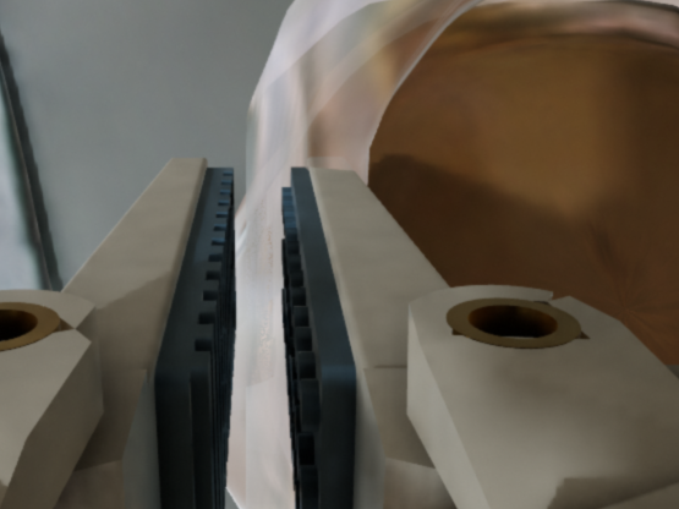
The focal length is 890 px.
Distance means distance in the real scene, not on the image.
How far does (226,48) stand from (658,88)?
0.14 meters

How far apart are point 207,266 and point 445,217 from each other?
0.07m

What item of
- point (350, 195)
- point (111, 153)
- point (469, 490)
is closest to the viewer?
point (469, 490)

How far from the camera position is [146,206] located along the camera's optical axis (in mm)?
80

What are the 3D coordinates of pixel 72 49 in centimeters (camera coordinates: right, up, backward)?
(-7.6, 5.8, -24.8)

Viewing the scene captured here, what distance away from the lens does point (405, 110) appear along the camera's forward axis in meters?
0.13

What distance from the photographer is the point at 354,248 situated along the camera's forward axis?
0.225ft

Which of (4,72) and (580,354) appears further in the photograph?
(4,72)

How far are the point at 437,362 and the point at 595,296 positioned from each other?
3.80 inches

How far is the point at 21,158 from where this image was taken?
0.24m

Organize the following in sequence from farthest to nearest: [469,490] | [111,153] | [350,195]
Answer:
[111,153], [350,195], [469,490]

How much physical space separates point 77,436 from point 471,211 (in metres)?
0.10

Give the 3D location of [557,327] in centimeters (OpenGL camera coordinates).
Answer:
(1.0, -0.3, -4.1)

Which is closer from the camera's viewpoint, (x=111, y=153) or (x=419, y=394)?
(x=419, y=394)

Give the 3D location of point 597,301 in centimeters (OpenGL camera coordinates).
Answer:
(3.6, -0.7, -12.8)

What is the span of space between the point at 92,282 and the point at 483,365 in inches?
1.31

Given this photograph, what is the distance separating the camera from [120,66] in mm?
248

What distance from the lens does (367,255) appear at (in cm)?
6.7

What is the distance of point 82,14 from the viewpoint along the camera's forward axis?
0.819 ft

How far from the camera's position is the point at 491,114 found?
0.13m

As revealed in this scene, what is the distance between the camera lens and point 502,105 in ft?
0.43
